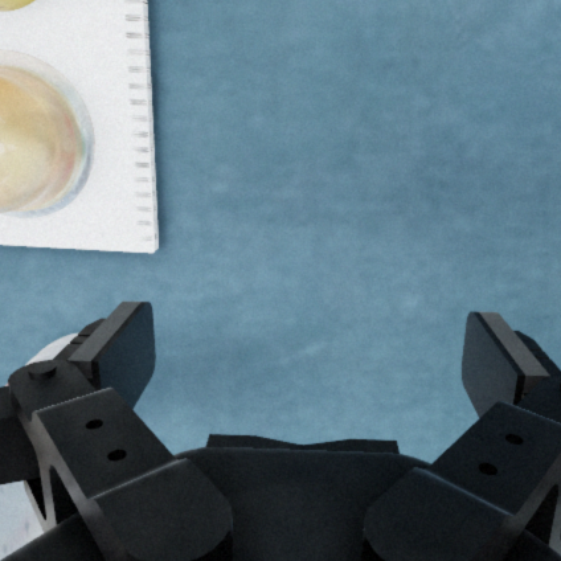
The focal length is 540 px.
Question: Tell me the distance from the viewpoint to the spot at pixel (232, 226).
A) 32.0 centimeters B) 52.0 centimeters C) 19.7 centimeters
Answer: A

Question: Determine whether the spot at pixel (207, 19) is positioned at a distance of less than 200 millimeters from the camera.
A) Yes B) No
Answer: B

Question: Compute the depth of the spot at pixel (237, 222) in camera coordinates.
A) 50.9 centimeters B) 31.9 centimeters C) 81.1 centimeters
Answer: B

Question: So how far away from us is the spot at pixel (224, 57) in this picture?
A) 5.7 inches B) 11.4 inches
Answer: B

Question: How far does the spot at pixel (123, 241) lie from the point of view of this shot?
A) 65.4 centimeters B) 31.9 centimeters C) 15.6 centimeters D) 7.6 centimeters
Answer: B

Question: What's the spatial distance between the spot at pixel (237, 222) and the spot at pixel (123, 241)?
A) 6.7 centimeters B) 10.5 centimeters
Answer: A

